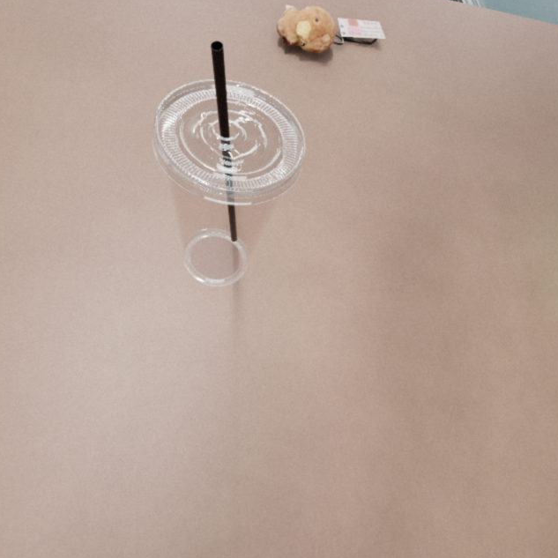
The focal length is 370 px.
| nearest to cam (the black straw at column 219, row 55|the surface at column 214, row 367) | the black straw at column 219, row 55 |
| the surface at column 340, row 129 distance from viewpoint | 51.5 cm |
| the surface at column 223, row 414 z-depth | 29.4 cm |
